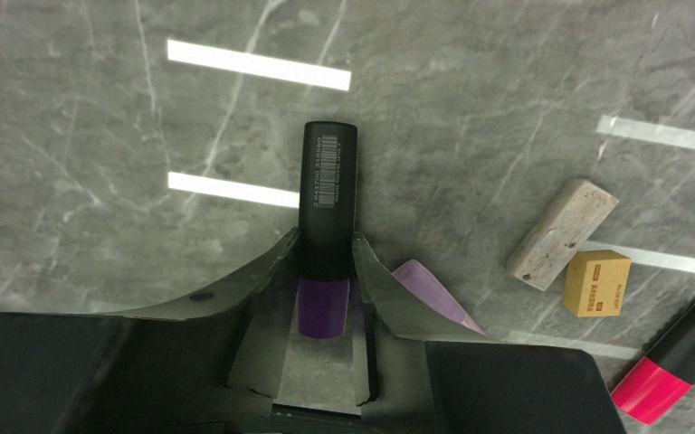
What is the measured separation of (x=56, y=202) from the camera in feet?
0.49

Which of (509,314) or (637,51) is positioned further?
(509,314)

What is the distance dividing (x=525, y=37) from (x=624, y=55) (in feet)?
0.15

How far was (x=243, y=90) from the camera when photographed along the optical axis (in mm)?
132

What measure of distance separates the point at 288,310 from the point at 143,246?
9.6cm

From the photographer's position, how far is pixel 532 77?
0.13 m

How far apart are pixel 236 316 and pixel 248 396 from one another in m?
0.03

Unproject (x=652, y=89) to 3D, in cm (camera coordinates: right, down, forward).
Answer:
(13.7, -5.8, 12.9)

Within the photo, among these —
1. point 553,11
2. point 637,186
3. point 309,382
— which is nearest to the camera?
point 553,11

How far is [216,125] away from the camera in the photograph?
0.14 m

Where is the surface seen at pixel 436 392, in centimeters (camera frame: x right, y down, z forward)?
(0.9, 1.8, 2.9)

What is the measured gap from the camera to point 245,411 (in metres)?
0.08

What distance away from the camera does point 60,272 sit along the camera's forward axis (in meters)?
0.16

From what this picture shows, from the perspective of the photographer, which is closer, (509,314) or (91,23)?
(91,23)

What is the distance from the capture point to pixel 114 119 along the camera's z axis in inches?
5.38

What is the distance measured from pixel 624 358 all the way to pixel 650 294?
0.04m

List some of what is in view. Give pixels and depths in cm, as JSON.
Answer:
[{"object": "beige eraser", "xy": [529, 262], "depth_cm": 14.2}, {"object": "yellow eraser", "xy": [590, 291], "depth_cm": 14.5}]

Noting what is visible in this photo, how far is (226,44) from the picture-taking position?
0.416 feet
